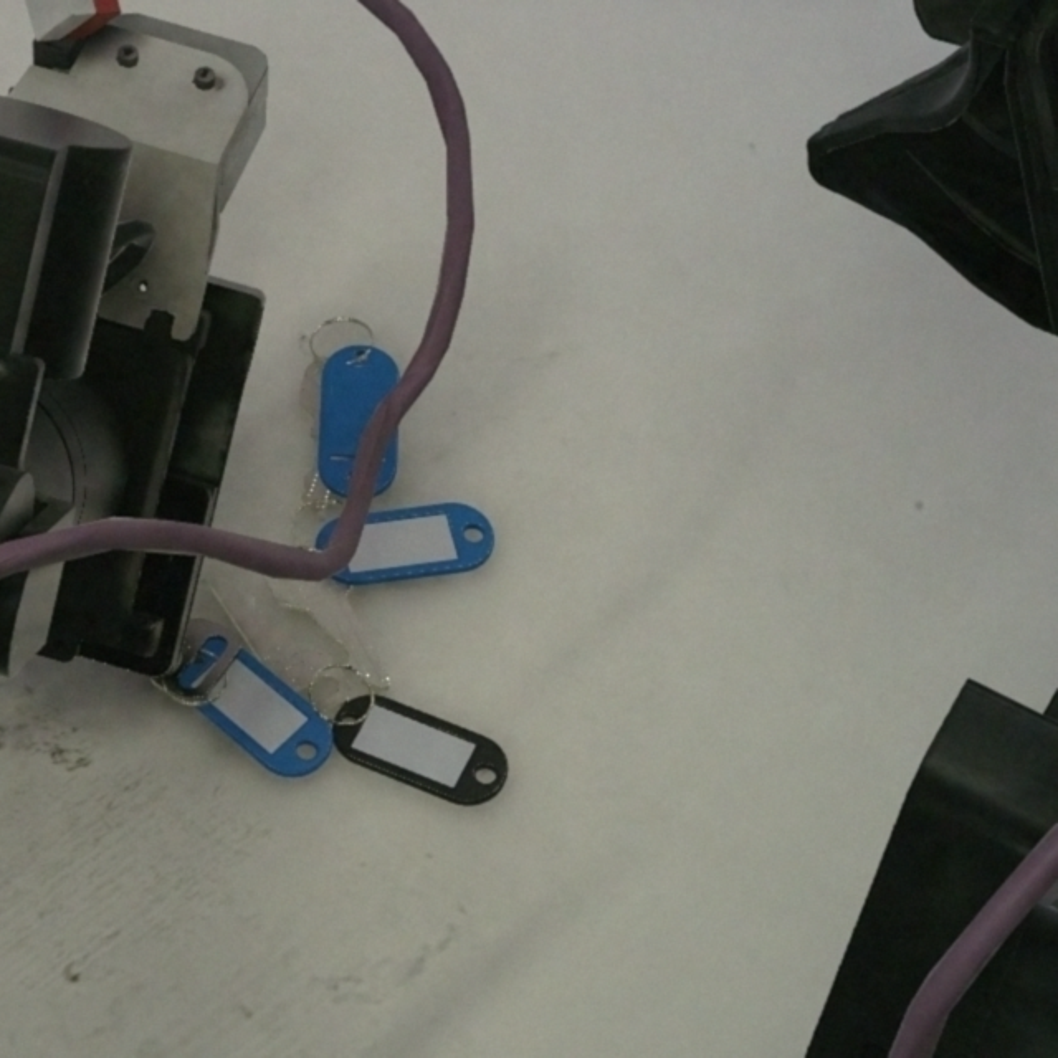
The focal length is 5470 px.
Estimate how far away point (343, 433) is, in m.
1.513
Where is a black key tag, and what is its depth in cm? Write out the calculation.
Pixel: (440, 748)
Opposite edges: (244, 640), (494, 796)
Apparent size = sqrt((494 - 244)^2 + (796 - 640)^2) = 295 px
Actual size: about 8.2 cm
Depth = focal length * actual size / apparent size = 5470 * 8.2 / 295 = 152.0 cm
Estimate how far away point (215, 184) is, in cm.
133.6
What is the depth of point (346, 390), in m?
1.520
